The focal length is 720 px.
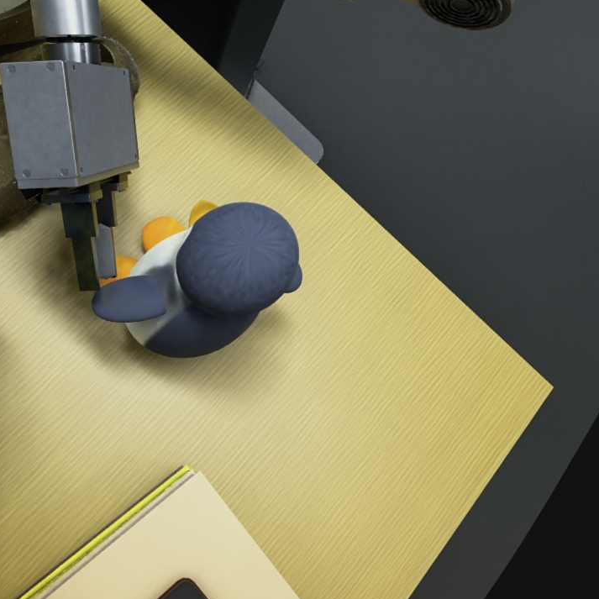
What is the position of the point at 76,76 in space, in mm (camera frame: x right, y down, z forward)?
(-153, -154, 500)

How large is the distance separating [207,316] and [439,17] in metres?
0.301

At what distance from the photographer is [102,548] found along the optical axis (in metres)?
0.585

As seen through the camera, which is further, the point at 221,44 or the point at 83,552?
the point at 221,44

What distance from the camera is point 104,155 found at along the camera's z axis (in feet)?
1.809

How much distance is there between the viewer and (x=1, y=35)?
2.222ft

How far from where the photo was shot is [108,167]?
0.560 m

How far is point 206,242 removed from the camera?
20.86 inches

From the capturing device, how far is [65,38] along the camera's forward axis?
529 mm

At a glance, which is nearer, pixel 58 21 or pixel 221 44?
pixel 58 21

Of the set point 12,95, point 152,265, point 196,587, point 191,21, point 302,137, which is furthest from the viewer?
point 302,137

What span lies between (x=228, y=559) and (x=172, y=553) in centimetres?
4.5

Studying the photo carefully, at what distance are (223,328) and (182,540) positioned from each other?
0.563 ft

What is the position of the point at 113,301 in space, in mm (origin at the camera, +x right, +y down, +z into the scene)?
(-151, 1, 589)

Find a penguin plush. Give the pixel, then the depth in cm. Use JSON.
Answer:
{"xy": [205, 272], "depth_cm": 52.8}

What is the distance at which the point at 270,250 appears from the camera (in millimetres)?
531

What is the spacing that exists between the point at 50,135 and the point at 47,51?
84 mm

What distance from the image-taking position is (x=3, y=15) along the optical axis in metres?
0.653
